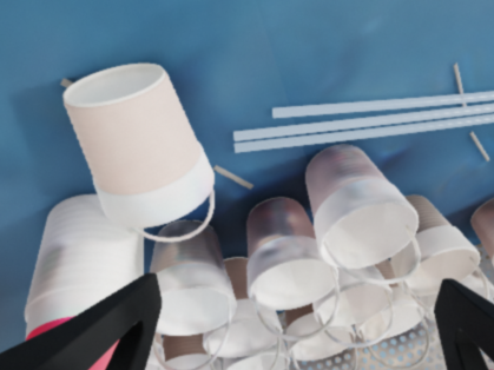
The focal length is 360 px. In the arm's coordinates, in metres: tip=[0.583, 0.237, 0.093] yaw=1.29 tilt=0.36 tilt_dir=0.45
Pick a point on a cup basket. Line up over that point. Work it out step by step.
Cup basket: at (131, 156)
Where the gripper would land: (235, 65)
Error right in the picture ≈ -0.063 m
Error up in the picture ≈ -0.015 m
Picture right, in the arm's axes = (cos(yaw), sin(yaw)) = (cos(1.29), sin(1.29)) = (0.277, 0.961)
Picture up, in the arm's axes = (-sin(yaw), cos(yaw)) = (-0.961, 0.277)
Move = error right × picture right + error up × picture up = -0.063 × (0.277, 0.961) + (-0.015) × (-0.961, 0.277) = (-0.003, -0.065) m
Goal = tip + move = (0.583, 0.237) + (-0.003, -0.065) = (0.580, 0.172) m
Distance to move = √((-0.003)² + (-0.065)²) = 0.065 m
Lined up to begin with (within 0.02 m)? 0.065 ≥ 0.02, so no
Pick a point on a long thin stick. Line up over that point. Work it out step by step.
Long thin stick: at (335, 108)
Where the gripper would land: (235, 65)
Error right in the picture ≈ 0.069 m
Error up in the picture ≈ -0.036 m
Picture right, in the arm's axes = (cos(yaw), sin(yaw)) = (cos(1.29), sin(1.29)) = (0.277, 0.961)
Picture up, in the arm's axes = (-sin(yaw), cos(yaw)) = (-0.961, 0.277)
Move = error right × picture right + error up × picture up = 0.069 × (0.277, 0.961) + (-0.036) × (-0.961, 0.277) = (0.054, 0.056) m
Goal = tip + move = (0.583, 0.237) + (0.054, 0.056) = (0.637, 0.293) m
Distance to move = √(0.054² + 0.056²) = 0.078 m
Lined up to begin with (within 0.02 m)? 0.078 ≥ 0.02, so no
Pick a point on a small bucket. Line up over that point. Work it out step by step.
Small bucket: at (374, 229)
Where the gripper would land: (235, 65)
Error right in the picture ≈ 0.097 m
Error up in the picture ≈ -0.126 m
Picture right, in the arm's axes = (cos(yaw), sin(yaw)) = (cos(1.29), sin(1.29)) = (0.277, 0.961)
Picture up, in the arm's axes = (-sin(yaw), cos(yaw)) = (-0.961, 0.277)
Move = error right × picture right + error up × picture up = 0.097 × (0.277, 0.961) + (-0.126) × (-0.961, 0.277) = (0.148, 0.058) m
Goal = tip + move = (0.583, 0.237) + (0.148, 0.058) = (0.731, 0.295) m
Distance to move = √(0.148² + 0.058²) = 0.159 m
Lined up to begin with (within 0.02 m)? 0.159 ≥ 0.02, so no
